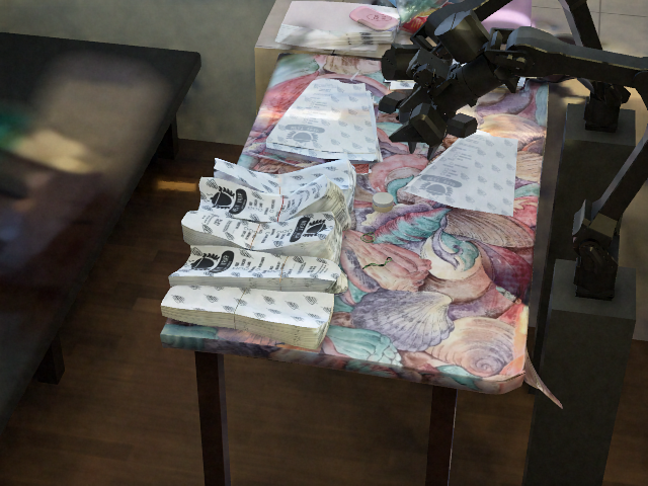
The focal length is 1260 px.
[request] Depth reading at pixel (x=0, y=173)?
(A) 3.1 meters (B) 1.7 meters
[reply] A
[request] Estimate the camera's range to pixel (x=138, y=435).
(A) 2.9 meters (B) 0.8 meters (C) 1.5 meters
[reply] A
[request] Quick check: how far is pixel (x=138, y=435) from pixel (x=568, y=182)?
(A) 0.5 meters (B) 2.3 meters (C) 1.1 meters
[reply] C
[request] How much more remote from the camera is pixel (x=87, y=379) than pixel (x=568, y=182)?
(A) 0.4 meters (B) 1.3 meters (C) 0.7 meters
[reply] A
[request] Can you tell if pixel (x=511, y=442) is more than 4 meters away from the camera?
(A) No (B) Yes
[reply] A
